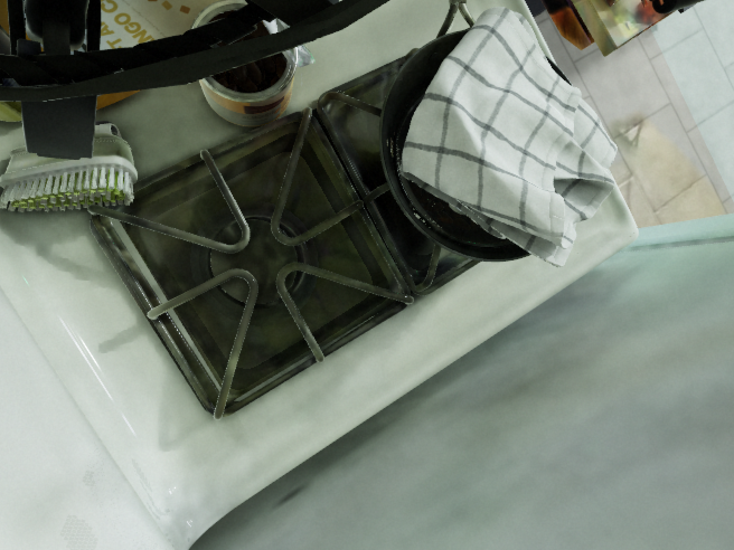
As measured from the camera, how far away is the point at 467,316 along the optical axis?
18.24 inches

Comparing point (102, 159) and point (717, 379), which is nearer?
point (717, 379)

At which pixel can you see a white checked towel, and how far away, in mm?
(467, 154), 335 mm

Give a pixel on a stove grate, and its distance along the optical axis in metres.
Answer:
(282,290), 0.393 metres

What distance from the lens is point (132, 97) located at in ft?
1.342

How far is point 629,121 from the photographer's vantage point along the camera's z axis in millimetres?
1595

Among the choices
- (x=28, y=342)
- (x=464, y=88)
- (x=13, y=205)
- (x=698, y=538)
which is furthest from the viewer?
(x=13, y=205)

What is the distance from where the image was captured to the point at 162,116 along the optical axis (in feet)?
1.358

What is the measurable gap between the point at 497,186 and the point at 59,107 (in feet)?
0.854

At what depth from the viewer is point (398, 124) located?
1.308ft

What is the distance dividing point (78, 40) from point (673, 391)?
1.250ft

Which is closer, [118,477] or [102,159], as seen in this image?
[118,477]

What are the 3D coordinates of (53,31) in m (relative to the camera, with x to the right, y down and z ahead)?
(-0.131, -0.102, 0.192)

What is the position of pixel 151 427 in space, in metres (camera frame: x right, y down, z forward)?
(-0.186, 0.132, 0.400)

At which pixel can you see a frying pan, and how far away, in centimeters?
(403, 87), 39.0 centimeters

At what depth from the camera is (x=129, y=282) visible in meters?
0.399

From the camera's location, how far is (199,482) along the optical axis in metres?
0.406

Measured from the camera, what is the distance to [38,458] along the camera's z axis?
0.232 meters

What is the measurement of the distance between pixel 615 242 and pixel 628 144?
4.447 ft

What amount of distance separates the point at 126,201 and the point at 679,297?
486 mm

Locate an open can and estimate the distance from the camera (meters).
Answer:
(269, 104), 0.384 meters
